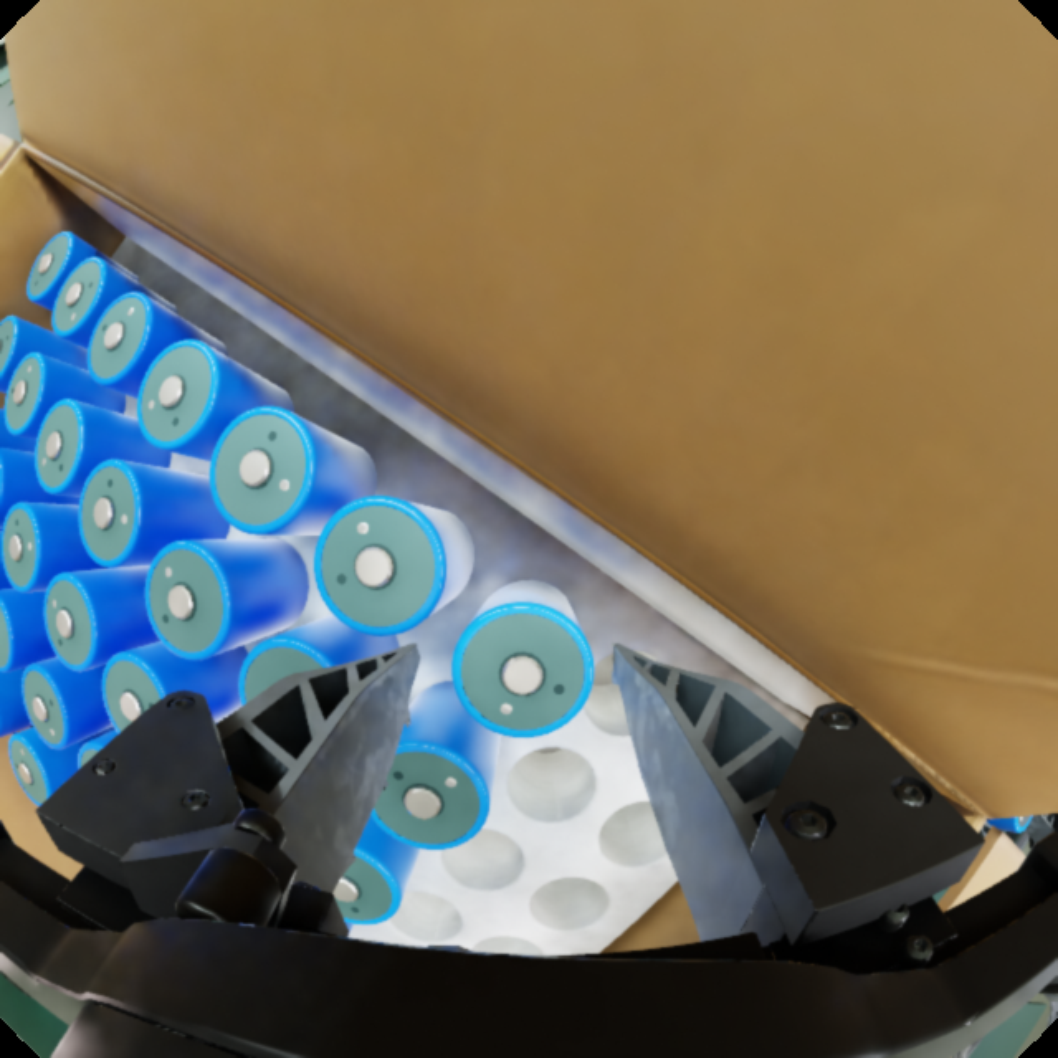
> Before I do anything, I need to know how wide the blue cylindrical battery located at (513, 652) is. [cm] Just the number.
4.0
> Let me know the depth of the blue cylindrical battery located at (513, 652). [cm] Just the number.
13.2
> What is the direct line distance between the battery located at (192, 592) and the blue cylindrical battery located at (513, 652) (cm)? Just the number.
10.4
